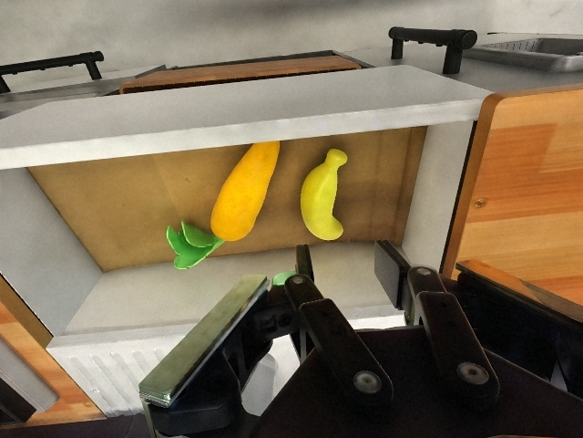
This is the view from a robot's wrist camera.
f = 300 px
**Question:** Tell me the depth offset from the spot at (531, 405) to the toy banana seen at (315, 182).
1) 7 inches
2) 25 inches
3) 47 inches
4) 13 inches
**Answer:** 1

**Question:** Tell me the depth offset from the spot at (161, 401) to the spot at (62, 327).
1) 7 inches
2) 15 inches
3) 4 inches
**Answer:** 1

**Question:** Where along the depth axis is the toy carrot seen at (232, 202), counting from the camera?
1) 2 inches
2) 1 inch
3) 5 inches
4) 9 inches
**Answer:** 4

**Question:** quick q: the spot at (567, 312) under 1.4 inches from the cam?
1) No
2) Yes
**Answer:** 1

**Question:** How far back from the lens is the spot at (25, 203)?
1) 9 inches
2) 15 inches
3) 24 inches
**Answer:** 1

